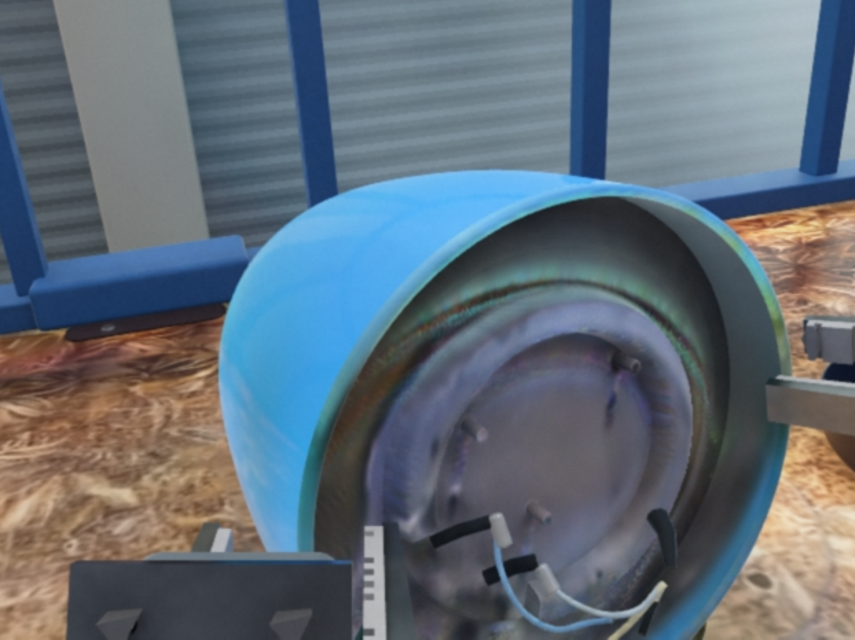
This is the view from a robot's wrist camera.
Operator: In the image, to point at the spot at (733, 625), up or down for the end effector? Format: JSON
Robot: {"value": "down"}
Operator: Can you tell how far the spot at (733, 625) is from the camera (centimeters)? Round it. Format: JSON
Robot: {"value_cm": 28}
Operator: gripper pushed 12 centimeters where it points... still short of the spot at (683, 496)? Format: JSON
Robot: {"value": false}
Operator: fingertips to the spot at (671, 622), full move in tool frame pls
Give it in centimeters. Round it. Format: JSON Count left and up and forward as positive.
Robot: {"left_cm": -11, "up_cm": -6, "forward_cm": 6}
